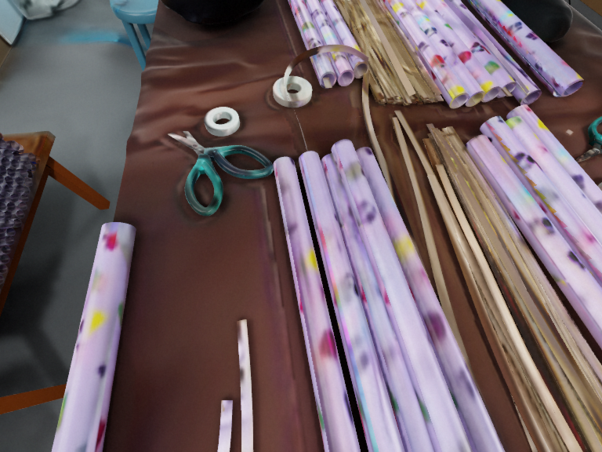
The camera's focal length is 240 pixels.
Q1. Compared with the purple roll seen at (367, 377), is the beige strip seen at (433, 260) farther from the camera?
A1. Yep

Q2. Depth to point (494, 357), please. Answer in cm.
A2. 23.2 cm

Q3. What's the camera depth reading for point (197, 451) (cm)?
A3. 19.2 cm

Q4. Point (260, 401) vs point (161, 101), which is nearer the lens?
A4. Point (260, 401)

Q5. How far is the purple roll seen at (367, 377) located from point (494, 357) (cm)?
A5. 14.0 cm

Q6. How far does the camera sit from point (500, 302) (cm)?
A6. 23.6 cm

